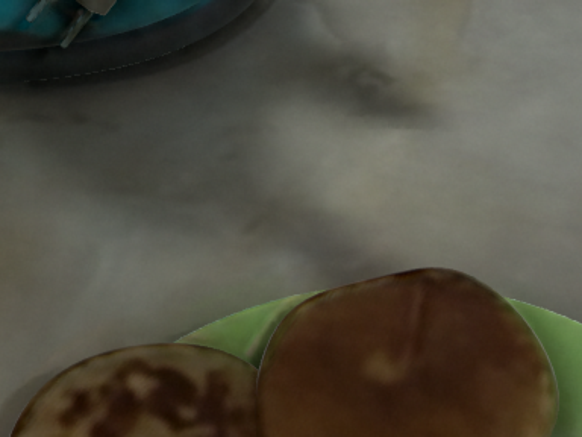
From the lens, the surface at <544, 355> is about 33.0 cm away.
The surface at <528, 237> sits 40.0 cm from the camera.
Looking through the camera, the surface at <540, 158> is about 42.8 cm away.
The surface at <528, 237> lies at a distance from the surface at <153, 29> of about 18.1 cm.
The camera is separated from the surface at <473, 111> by 45.2 cm.
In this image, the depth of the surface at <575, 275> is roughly 38.5 cm.
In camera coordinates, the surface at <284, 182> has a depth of 43.3 cm.
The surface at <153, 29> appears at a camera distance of 48.7 cm.
